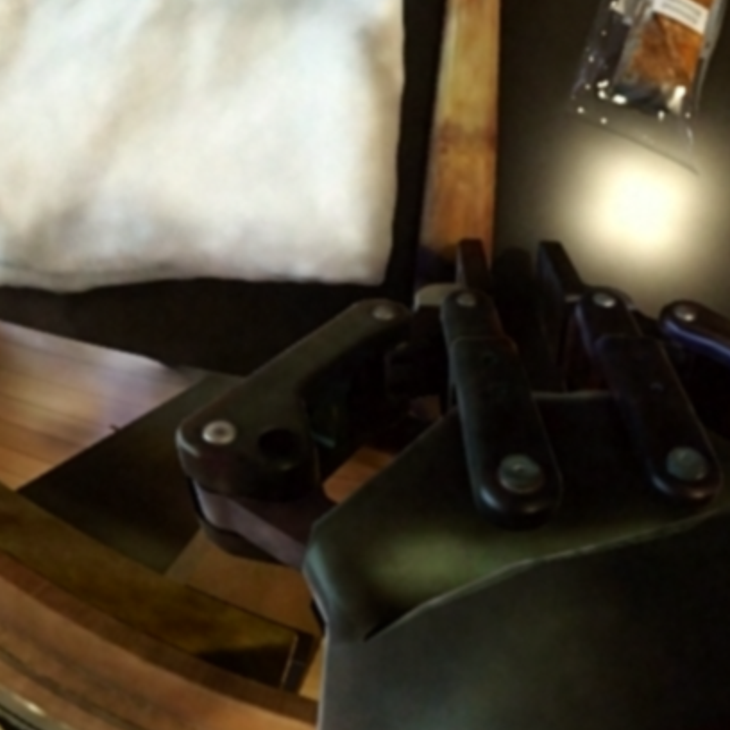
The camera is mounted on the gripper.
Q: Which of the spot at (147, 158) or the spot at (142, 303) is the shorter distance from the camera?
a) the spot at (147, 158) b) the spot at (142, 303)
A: a
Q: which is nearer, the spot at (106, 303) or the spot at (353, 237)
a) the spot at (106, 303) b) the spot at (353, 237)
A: b
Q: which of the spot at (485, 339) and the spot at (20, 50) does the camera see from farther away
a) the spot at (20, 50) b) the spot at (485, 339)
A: a
